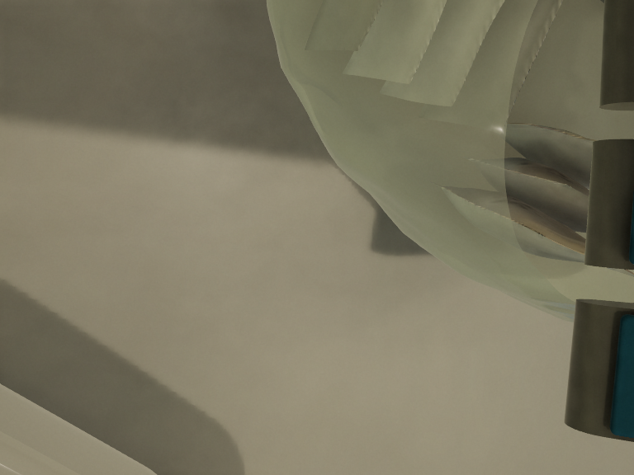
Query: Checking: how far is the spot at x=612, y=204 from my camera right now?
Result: 13.4 centimeters
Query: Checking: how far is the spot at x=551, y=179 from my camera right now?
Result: 18.8 centimeters
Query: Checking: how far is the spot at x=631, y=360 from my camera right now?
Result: 12.8 centimeters
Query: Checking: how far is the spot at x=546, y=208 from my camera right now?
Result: 20.0 centimeters
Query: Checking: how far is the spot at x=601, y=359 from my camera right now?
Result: 13.2 centimeters
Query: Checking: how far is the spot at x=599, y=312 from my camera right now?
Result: 13.3 centimeters
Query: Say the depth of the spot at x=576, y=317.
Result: 13.8 centimeters
